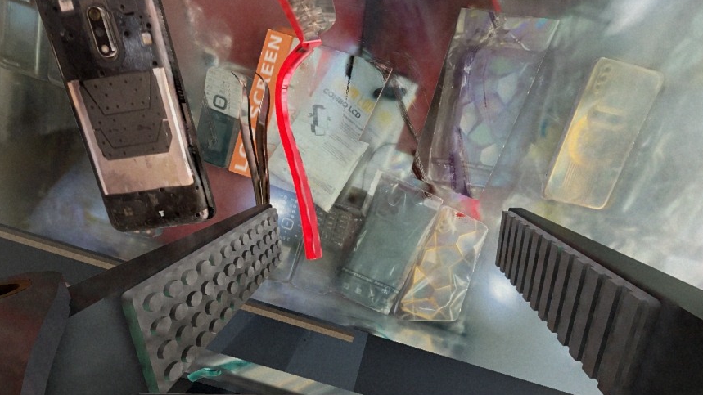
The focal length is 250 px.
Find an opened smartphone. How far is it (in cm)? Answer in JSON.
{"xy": [122, 57], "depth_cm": 15.4}
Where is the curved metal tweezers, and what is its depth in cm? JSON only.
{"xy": [262, 178], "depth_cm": 16.8}
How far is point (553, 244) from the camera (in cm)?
6.3
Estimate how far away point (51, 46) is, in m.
0.153
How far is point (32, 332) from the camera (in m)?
0.026
